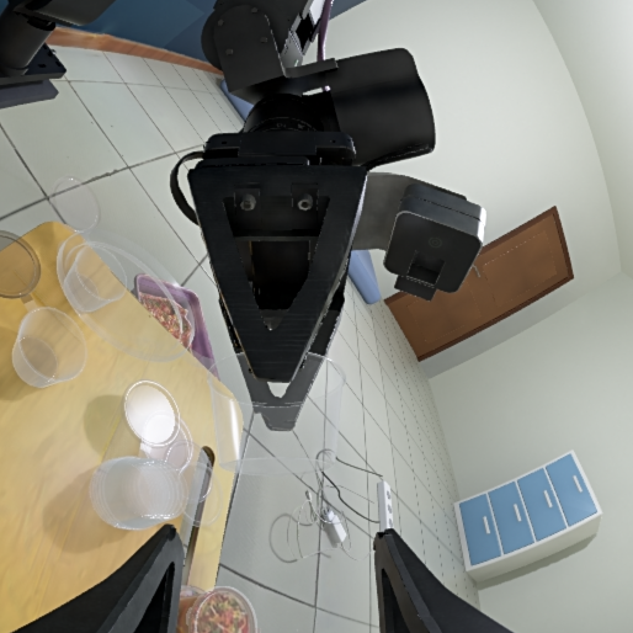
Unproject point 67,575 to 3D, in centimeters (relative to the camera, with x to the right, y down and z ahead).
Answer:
(-14.3, 16.0, 14.1)

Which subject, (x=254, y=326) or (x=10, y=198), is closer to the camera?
(x=254, y=326)

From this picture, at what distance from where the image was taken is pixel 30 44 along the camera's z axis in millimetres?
191

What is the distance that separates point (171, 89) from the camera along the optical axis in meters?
1.186

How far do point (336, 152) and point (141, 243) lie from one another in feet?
2.201

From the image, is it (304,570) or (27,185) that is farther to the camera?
(304,570)

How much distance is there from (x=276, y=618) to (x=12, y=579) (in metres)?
0.589

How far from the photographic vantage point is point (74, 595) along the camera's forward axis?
13.6 centimetres

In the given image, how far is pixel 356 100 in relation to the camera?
18.9 centimetres

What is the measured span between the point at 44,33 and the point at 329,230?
0.353m

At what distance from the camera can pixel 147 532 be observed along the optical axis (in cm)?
21.0

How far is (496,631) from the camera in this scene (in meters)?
0.051

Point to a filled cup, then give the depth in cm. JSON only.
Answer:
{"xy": [207, 626], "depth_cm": 14.6}

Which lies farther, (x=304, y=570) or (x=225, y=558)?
(x=304, y=570)

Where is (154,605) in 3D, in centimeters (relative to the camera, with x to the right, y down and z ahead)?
(-4.8, 9.2, 8.1)

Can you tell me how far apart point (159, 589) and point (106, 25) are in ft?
4.094

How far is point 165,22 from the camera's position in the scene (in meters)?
0.915

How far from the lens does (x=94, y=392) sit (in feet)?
0.761

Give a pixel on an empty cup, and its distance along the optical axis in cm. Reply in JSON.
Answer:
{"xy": [272, 423], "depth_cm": 10.3}
